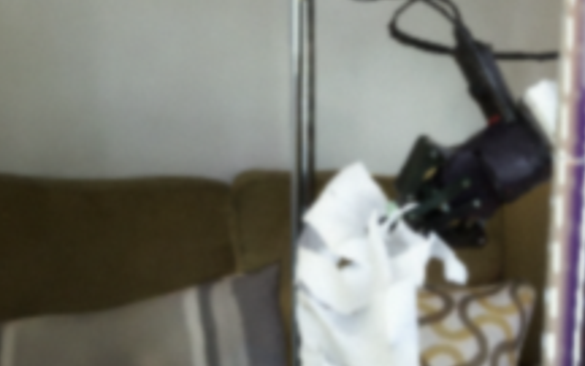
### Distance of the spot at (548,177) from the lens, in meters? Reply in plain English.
About 1.03 meters.

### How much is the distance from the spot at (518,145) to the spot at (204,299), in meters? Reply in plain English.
~1.29 meters

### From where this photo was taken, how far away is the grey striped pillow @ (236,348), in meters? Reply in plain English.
Estimated at 2.20 meters.

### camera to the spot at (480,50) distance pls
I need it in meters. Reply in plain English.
Maybe 1.07 meters.

